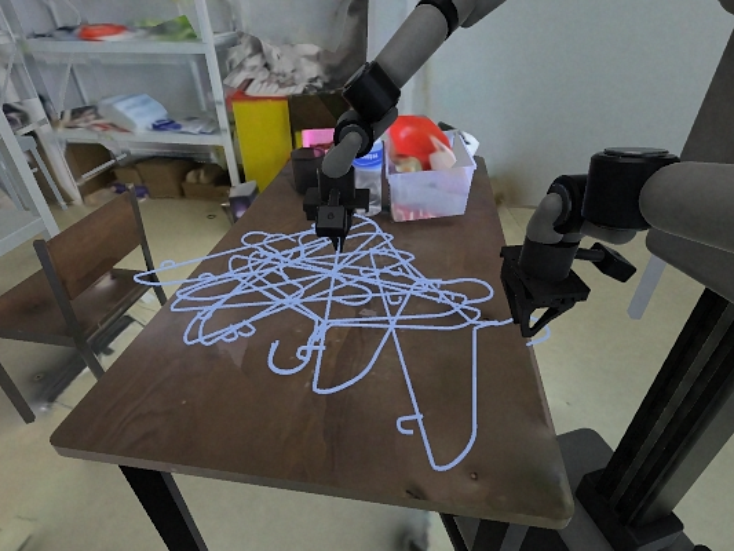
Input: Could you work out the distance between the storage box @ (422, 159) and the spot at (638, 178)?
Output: Measured point to point, the storage box @ (422, 159) and the spot at (638, 178) are 27.1 in apart.
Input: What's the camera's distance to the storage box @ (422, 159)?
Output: From the look of it, the storage box @ (422, 159) is 38.7 in from the camera.
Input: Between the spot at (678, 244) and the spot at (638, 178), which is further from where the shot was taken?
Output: Of the two, the spot at (638, 178) and the spot at (678, 244), the farther is the spot at (678, 244).
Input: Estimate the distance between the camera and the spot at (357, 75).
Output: The camera is separated from the spot at (357, 75) by 21.6 in.
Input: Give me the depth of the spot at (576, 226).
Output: The camera sees the spot at (576, 226) at a depth of 15.8 in.
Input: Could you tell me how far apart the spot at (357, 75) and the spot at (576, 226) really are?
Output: Straight-line distance, the spot at (357, 75) to the spot at (576, 226): 13.1 in.
